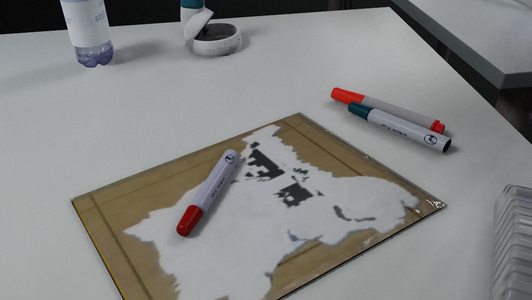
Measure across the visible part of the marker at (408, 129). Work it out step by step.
Physical span: about 9.2 cm
Endpoints: (368, 114), (449, 146)
Span in pixels = sqrt((449 - 368)^2 + (146 - 114)^2) = 87 px
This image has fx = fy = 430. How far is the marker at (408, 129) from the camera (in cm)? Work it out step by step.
Depth = focal length * physical span / span in pixels = 430 * 9.2 / 87 = 45.5 cm
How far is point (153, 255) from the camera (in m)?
0.373
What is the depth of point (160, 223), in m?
0.403
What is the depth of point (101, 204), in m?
0.429
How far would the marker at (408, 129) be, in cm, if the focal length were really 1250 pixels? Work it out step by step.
Depth = focal length * physical span / span in pixels = 1250 * 9.2 / 87 = 132.2 cm
